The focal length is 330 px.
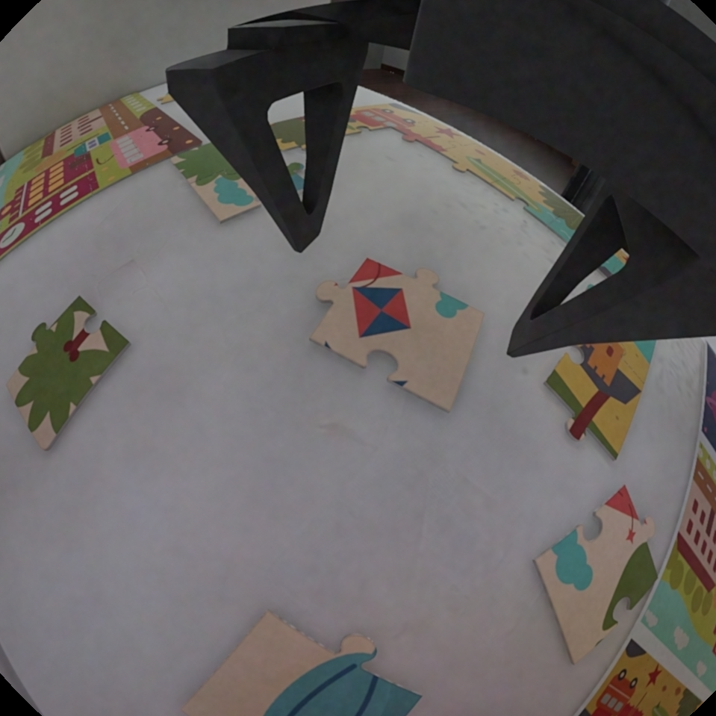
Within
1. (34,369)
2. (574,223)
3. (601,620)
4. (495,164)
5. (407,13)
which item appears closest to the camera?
(407,13)

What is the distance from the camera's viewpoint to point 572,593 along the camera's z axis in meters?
0.082

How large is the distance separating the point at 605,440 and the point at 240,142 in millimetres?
168

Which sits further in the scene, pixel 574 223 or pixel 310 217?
pixel 574 223

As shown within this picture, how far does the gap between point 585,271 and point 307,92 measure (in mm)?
106

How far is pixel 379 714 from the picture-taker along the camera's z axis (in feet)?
0.197

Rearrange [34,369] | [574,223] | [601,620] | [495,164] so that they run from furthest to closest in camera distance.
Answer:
[495,164] > [574,223] > [34,369] > [601,620]

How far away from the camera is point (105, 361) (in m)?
0.107

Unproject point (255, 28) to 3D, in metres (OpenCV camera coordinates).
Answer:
(-0.025, -0.078, 0.048)

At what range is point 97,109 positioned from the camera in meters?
0.266

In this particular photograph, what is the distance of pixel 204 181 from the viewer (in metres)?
0.169

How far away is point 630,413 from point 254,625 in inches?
6.98

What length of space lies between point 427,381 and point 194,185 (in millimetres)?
174

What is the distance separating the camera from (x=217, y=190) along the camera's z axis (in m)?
0.164

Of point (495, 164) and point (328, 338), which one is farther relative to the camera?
point (495, 164)

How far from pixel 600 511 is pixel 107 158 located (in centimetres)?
39.1

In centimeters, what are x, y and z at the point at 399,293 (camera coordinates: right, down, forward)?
(1.7, -2.7, 13.8)

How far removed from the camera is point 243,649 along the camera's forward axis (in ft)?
0.223

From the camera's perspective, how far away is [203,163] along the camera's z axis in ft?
0.588

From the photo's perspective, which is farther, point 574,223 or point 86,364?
point 574,223

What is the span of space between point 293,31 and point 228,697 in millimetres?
181

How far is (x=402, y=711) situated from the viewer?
6.1cm

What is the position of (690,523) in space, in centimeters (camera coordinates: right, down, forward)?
(17.2, 8.6, 9.5)
